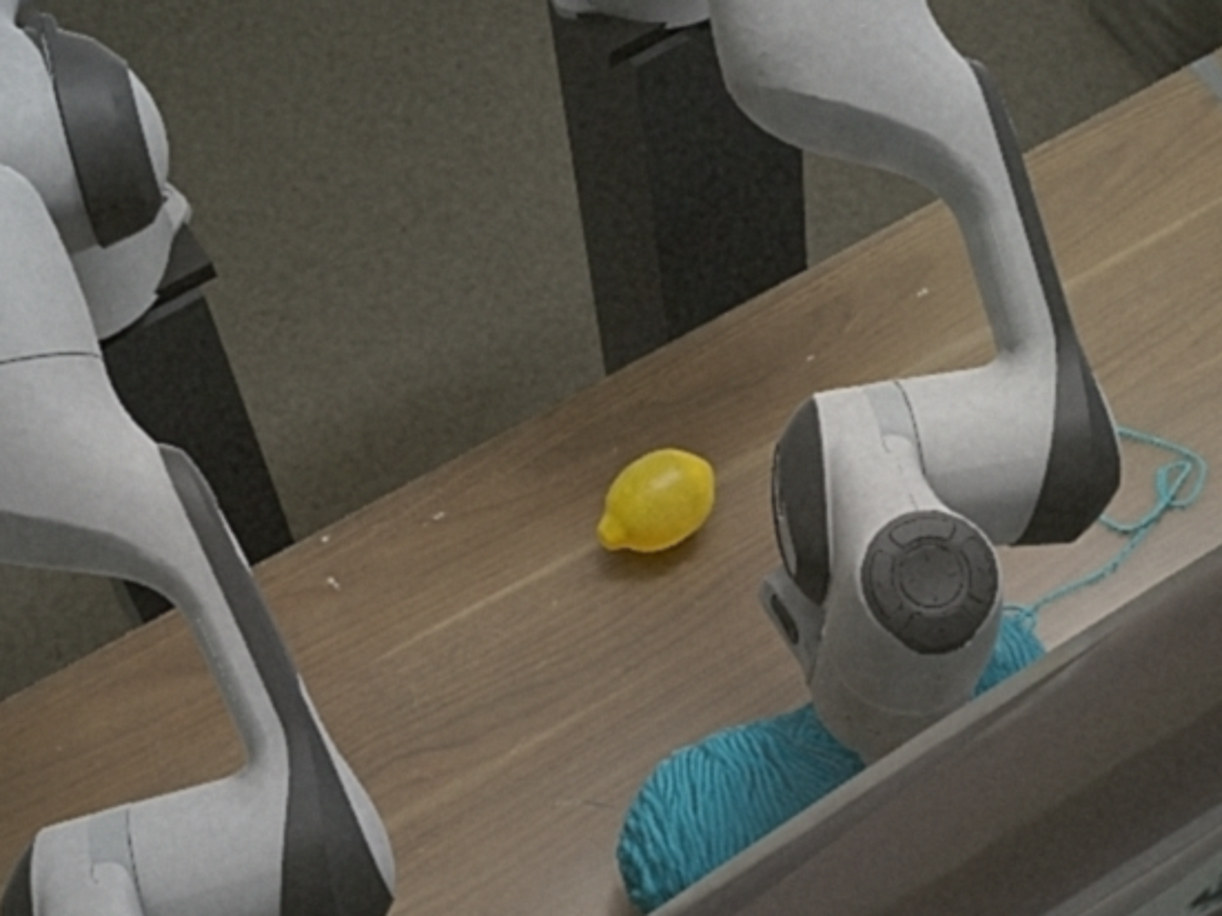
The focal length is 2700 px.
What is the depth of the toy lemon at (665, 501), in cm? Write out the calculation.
True size ≈ 6.9 cm
Edges: (606, 501), (711, 501)
Apparent size = 711 - 606 = 105 px
Depth = focal length * true size / apparent size = 2700 * 6.9 / 105 = 177.4 cm
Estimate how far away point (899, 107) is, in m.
1.38
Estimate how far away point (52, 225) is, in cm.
130.3
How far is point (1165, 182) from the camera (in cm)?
188.4
